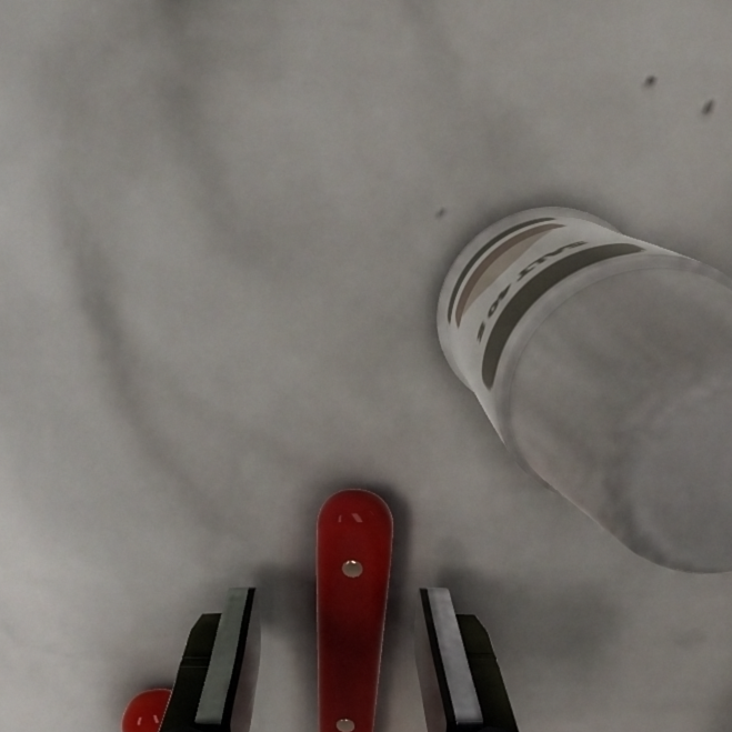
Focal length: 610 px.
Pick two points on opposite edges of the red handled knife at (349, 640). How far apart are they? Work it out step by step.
Actual size ~ 1.6 cm
Edges: (317, 640), (383, 640)
Apparent size = 383 - 317 = 66 px
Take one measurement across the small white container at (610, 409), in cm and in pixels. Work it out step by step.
Actual size ~ 3.7 cm
Edges: (551, 491), (714, 267)
Apparent size = sqrt((714 - 551)**2 + (491 - 267)**2) = 277 px
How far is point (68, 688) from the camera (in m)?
0.165
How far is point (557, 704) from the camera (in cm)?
16.6
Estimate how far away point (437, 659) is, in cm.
12.0
